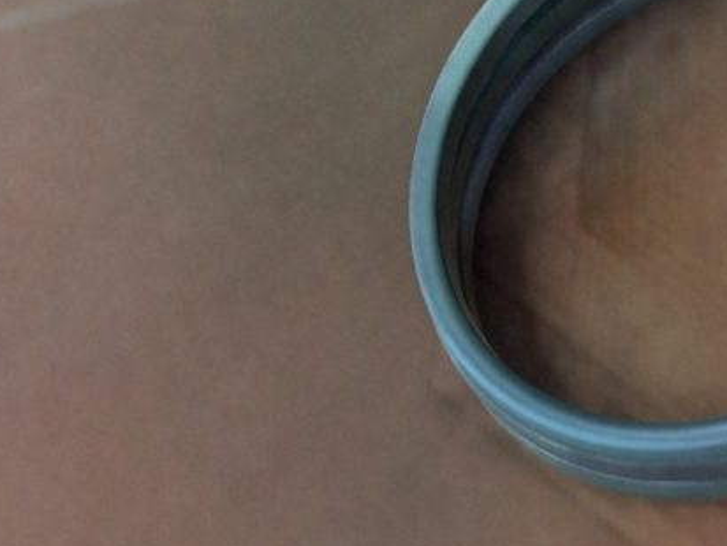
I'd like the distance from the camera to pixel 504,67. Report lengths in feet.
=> 7.6 feet
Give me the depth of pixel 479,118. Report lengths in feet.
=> 7.6 feet
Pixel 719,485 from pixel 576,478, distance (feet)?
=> 0.2 feet
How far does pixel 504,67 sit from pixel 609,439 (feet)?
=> 0.7 feet
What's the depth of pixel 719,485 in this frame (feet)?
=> 7.2 feet
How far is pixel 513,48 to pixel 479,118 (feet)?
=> 0.1 feet
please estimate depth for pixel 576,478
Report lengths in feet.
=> 7.4 feet
